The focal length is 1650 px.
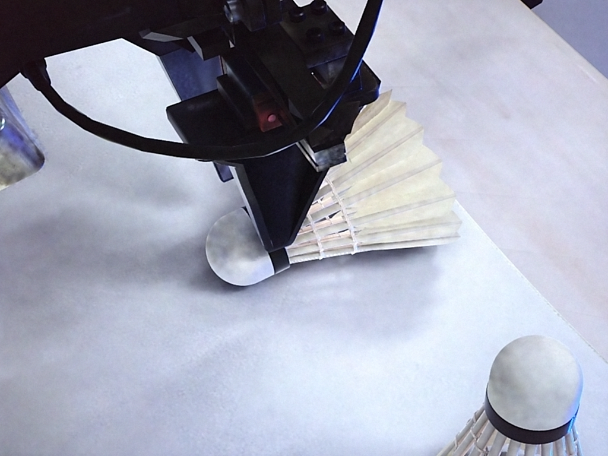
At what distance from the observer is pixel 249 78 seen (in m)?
0.481

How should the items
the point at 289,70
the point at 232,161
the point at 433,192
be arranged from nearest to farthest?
1. the point at 289,70
2. the point at 232,161
3. the point at 433,192

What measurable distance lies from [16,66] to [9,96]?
1.30 inches

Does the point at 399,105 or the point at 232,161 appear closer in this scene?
the point at 232,161

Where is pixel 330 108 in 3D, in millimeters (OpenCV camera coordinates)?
(7, -31, 429)

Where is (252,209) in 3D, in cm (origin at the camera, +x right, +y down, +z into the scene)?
(-1.7, -0.6, 52.7)

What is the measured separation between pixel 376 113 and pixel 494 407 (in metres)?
0.140

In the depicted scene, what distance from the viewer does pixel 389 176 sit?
55.2 centimetres

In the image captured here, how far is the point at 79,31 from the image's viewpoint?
0.470 meters

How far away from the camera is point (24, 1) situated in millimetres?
485

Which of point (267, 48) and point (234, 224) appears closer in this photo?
point (267, 48)

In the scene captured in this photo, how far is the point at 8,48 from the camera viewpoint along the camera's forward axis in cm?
47.1

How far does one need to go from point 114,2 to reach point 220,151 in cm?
6.2

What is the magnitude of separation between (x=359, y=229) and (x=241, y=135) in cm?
12.4

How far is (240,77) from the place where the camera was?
0.482m

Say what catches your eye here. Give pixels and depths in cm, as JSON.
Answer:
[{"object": "badminton shuttlecock", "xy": [518, 384], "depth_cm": 44.7}]

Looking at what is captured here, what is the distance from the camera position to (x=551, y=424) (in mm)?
451

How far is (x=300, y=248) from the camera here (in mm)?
563
